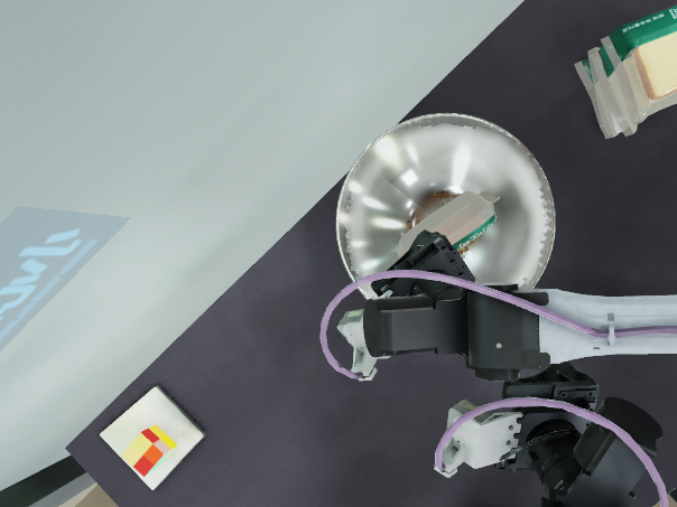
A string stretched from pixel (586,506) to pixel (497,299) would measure 201 mm.
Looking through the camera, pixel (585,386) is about 674 mm away.
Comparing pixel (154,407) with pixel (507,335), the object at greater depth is pixel (154,407).
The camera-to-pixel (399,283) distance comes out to 722 mm.
